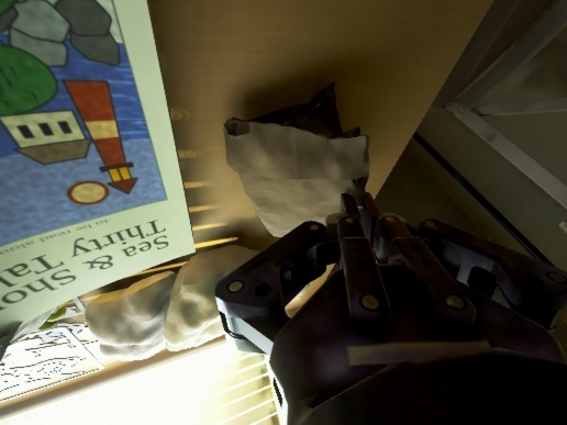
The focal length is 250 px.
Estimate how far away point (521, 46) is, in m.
0.515
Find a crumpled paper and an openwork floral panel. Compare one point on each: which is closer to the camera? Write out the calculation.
Crumpled paper: pixel (308, 176), depth ≈ 14.9 cm
Openwork floral panel: pixel (31, 345), depth ≈ 19.3 cm
Comparison: 14.9 < 19.3
Answer: crumpled paper
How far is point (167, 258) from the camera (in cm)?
19.0
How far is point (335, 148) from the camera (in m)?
0.143
